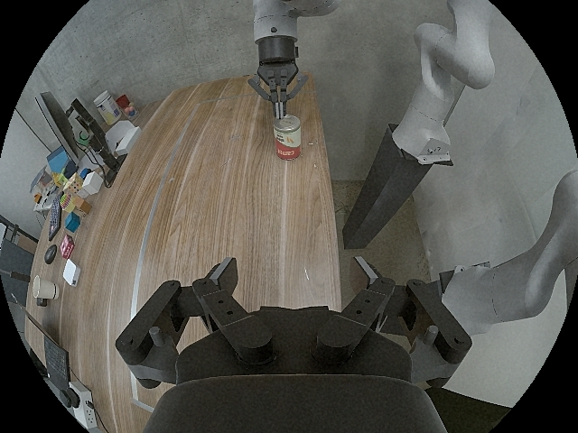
Are my fingertips within 20 inches of the soup can at pixel x=289, y=124? Reply YES or NO.
Answer: YES
Which side of the fingers is the spot at pixel x=280, y=238 on, and how far over? Reply in plain English.
Answer: The off-center distance of the spot at pixel x=280, y=238 from the gripper centerline is 1.0 inches left.
how far till the fingertips are even with the spot at pixel x=280, y=238
Reply in plain English.
Answer: The fingertips would come level with the spot at pixel x=280, y=238 after a forward move of 10.3 inches.
The spot at pixel x=270, y=80 - up or down from the tool axis in the wrist image? Reply in plain English.
Answer: From the wrist cam's viewpoint, getting the tool on the spot at pixel x=270, y=80 means going up.
